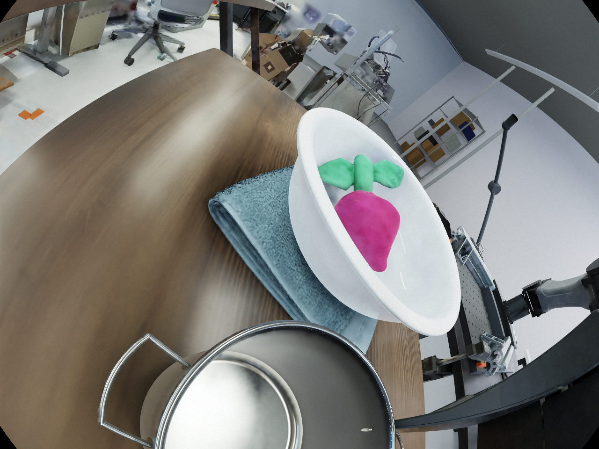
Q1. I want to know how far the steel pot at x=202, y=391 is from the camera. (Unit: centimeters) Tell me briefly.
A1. Close to 9.7 cm.

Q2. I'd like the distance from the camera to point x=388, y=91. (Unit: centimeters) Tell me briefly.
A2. Approximately 115.6 cm.

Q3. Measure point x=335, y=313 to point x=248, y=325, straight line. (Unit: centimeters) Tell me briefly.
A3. Estimated: 6.9 cm.

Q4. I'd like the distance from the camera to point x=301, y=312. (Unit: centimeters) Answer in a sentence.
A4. It's roughly 16.9 cm from the lens.

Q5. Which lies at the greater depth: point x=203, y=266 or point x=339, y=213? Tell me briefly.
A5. point x=339, y=213

